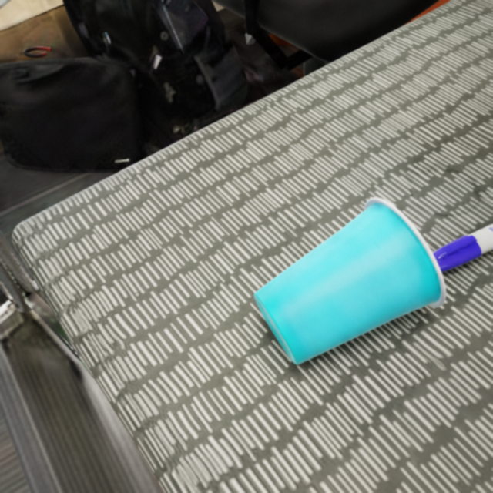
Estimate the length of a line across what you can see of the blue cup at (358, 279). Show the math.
Actual size ≈ 12.4 cm
Edges: (271, 329), (425, 241)
Apparent size = √((425 - 271)² + (329 - 241)²) = 177 px
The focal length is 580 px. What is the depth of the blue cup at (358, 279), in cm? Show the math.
Distance from the camera = focal length · actual size / apparent size = 580 · 12.4 / 177 = 40.6 cm
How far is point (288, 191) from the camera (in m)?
0.57
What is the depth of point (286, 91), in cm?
67.8
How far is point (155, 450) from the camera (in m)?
0.42
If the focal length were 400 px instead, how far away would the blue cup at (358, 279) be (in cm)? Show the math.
Distance from the camera = focal length · actual size / apparent size = 400 · 12.4 / 177 = 28.0 cm
